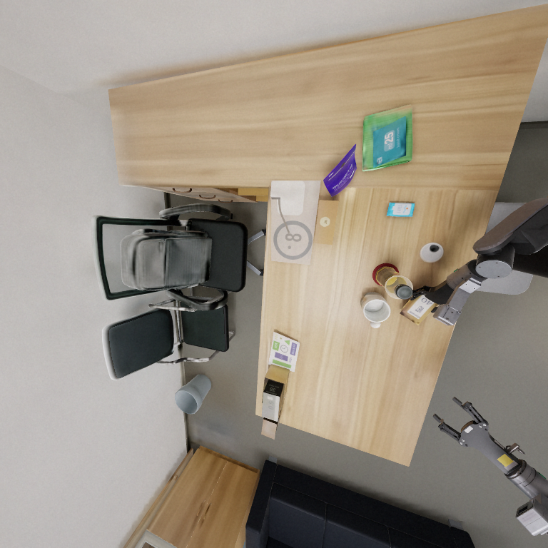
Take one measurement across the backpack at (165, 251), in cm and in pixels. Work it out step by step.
Actual size ≈ 33.3 cm
Opposite edges: (165, 230), (165, 288)
Size in pixels = 288 − 230 = 58 px
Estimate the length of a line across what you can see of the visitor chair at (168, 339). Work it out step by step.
Actual size ≈ 48.1 cm
Opposite edges: (160, 301), (174, 364)
Size in pixels = √((174 − 160)² + (364 − 301)²) = 65 px
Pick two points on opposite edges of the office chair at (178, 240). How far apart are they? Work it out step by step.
Actual size ≈ 57.4 cm
Opposite edges: (178, 206), (178, 300)
Size in pixels = 300 − 206 = 94 px
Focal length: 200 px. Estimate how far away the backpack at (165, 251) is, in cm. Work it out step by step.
Distance = focal length × actual size / size in pixels = 200 × 33.3 / 58 = 114.8 cm
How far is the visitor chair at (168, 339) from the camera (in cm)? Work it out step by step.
Distance = focal length × actual size / size in pixels = 200 × 48.1 / 65 = 148.0 cm
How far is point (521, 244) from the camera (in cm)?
46.2
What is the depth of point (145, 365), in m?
1.41
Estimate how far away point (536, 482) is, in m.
0.44
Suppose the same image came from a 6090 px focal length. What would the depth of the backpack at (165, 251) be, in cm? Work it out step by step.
Distance = focal length × actual size / size in pixels = 6090 × 33.3 / 58 = 3496.5 cm
